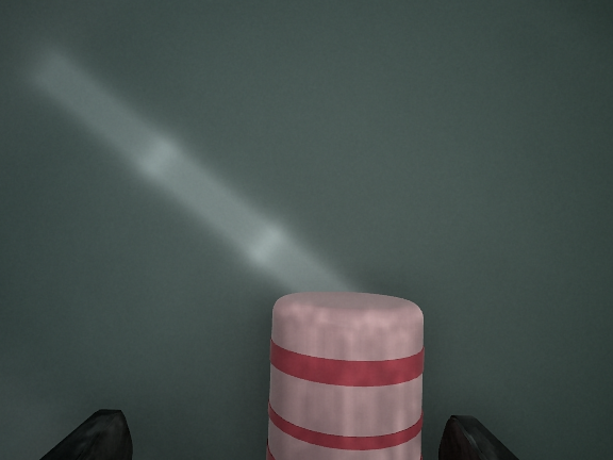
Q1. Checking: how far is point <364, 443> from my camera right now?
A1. 6.9 cm

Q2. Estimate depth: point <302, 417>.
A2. 7.2 cm

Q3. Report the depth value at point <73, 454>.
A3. 7.2 cm

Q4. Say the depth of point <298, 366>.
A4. 7.3 cm

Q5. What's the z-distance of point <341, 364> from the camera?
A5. 7.0 cm

